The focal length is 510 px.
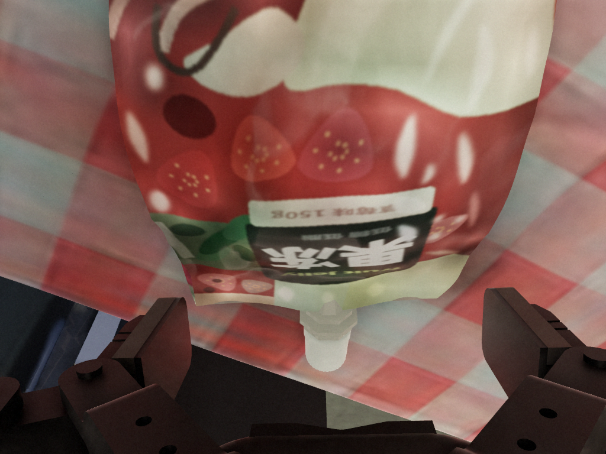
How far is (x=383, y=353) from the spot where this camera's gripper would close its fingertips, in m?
0.045

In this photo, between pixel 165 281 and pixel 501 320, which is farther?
pixel 165 281

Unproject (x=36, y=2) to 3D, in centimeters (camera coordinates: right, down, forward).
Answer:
(-5.9, -5.0, 11.2)

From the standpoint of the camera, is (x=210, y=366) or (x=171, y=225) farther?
(x=210, y=366)

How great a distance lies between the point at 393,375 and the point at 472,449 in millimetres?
130

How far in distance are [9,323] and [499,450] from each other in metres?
0.319

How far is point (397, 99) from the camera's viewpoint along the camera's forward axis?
92mm

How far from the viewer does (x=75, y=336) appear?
36.4 cm

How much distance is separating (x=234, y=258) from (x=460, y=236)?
5.7cm

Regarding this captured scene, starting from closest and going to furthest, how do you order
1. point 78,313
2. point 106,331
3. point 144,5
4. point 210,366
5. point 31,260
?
1. point 144,5
2. point 31,260
3. point 210,366
4. point 78,313
5. point 106,331

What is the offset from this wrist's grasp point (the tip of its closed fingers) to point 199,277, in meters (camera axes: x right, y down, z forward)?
(-0.039, -0.012, -0.009)

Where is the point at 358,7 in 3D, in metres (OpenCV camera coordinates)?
(0.009, -0.036, 0.084)

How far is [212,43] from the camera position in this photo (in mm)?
87

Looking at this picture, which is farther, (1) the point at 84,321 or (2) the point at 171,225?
(1) the point at 84,321

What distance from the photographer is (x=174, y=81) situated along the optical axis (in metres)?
0.092

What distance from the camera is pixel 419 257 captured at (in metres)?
0.131

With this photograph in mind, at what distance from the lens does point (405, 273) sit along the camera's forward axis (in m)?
0.143

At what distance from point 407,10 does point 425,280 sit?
82mm

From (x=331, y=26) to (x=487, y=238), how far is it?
92 millimetres

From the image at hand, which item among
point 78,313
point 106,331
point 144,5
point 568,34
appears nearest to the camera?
point 144,5

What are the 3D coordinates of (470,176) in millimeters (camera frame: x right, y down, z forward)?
(35, -11, 106)

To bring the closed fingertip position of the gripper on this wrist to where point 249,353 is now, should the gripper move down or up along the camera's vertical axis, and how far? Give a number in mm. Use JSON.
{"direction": "down", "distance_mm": 20}

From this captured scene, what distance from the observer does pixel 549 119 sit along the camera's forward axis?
0.422 ft

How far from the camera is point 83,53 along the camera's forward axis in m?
0.119

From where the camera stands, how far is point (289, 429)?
8.6 centimetres

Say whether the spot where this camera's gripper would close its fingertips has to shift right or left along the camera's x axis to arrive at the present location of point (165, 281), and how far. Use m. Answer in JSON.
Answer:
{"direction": "left", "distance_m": 0.054}

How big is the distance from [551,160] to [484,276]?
4.4 centimetres
